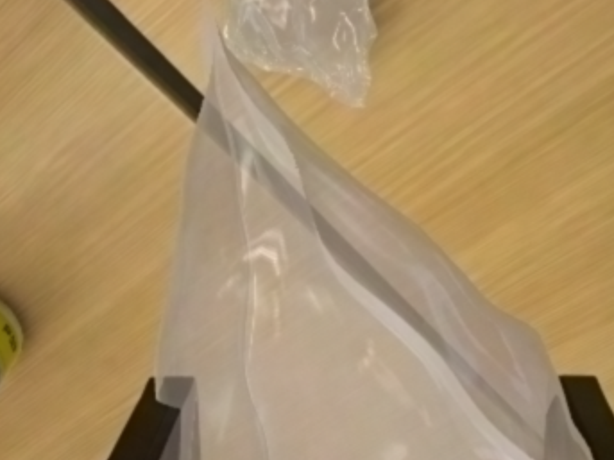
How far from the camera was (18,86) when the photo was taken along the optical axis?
67.6 cm

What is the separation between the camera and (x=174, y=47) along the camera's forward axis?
64.2 centimetres

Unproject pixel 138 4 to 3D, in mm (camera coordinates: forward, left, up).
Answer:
(632, 88, 118)

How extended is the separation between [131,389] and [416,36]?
0.325m

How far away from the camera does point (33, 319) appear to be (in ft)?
2.537

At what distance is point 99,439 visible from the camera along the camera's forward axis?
0.826 metres

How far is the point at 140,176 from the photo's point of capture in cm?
69.5

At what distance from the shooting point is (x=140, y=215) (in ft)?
2.331

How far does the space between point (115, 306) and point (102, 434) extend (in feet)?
0.384

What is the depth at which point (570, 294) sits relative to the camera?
2.246 feet

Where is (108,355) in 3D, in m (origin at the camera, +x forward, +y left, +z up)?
(0.779, 0.130, -0.083)

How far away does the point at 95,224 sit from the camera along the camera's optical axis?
0.720 m

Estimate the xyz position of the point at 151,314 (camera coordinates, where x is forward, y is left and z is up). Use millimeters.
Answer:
(752, 99, -54)

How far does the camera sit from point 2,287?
0.762 m
